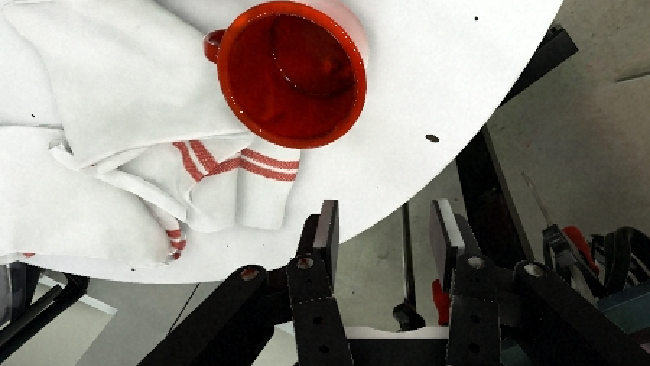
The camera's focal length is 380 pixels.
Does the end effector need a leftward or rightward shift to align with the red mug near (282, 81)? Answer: left
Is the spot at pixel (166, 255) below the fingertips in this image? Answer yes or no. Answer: yes
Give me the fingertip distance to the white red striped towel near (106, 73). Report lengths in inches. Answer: 11 inches
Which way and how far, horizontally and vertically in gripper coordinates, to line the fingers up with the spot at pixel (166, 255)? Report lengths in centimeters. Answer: 22 centimeters left; 16 centimeters down
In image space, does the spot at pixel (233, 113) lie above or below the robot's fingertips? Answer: above
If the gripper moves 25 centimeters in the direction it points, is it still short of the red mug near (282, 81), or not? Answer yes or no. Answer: no
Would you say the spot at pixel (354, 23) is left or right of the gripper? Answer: left
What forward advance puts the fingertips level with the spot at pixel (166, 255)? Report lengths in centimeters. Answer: 17 centimeters
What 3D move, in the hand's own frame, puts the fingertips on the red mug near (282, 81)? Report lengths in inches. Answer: 3 inches left / 1 inch up / 6 inches forward
